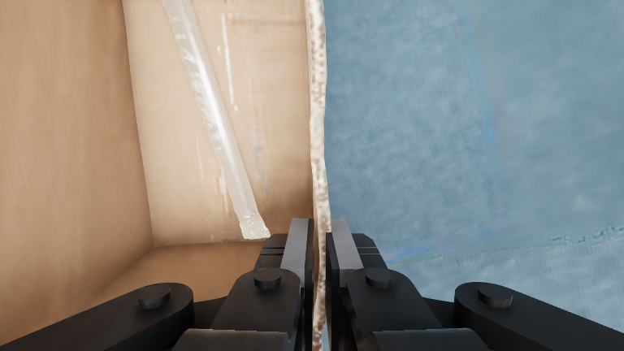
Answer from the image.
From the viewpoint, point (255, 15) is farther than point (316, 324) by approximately 12.8 cm.
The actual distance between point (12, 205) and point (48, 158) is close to 2.7 cm.
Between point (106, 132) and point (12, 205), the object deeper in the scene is point (106, 132).
